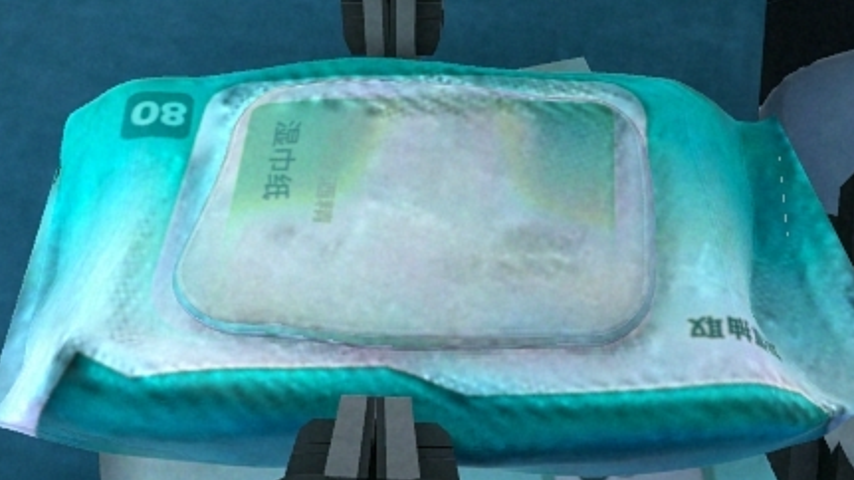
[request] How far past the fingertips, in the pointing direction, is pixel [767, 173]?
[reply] 0.071 m
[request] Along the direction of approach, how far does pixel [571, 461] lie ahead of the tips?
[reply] 0.021 m
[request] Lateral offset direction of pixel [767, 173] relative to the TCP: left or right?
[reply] right
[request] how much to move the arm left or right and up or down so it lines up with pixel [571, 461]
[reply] 0.043 m to the right / 0.010 m down
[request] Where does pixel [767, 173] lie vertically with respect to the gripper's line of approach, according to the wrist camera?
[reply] 0.048 m up
